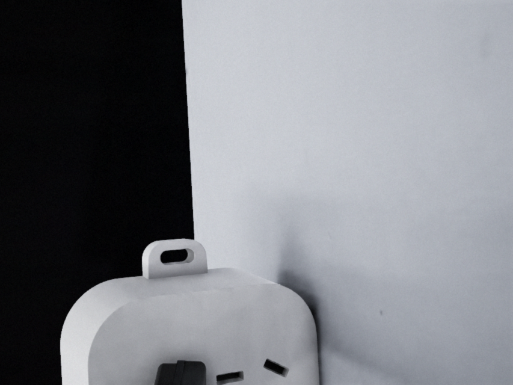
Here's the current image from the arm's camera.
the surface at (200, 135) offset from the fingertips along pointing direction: 13 cm
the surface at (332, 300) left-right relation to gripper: right
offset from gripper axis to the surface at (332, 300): 4 cm right, 2 cm up
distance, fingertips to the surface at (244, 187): 9 cm
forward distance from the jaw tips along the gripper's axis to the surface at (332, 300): 2 cm
